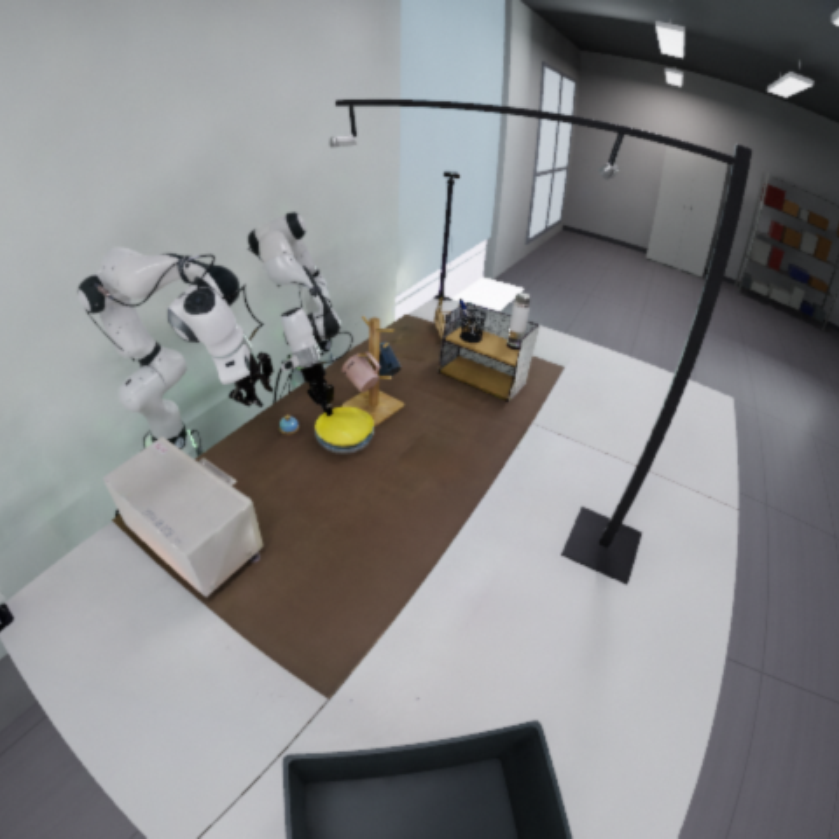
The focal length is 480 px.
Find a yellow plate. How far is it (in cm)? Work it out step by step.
Position in the image: (345, 418)
Edge pixels: (315, 426), (371, 426)
Apparent span = 371 - 315 = 56 px
Physical span: about 17.8 cm
Distance from the camera = focal length * physical span / apparent span = 480 * 17.8 / 56 = 152.6 cm
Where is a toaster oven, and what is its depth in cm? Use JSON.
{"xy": [145, 490], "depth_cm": 104.4}
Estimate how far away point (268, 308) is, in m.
2.225
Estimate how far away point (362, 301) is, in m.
2.873
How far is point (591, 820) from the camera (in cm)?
59.5
